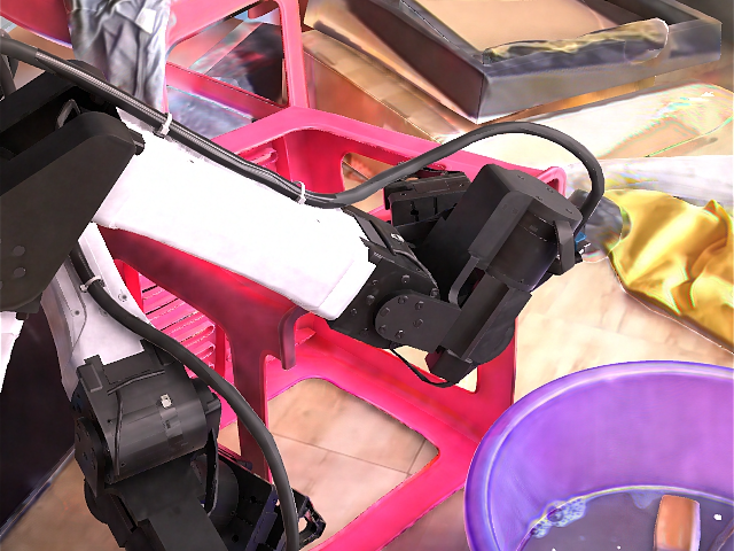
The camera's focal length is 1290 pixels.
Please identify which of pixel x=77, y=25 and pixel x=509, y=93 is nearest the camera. Pixel x=77, y=25
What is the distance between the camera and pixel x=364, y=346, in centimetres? Approximately 132 centimetres
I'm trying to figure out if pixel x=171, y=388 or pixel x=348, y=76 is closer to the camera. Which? Pixel x=171, y=388
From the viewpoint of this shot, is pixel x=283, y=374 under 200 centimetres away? Yep
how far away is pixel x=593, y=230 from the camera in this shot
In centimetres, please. Approximately 150 centimetres
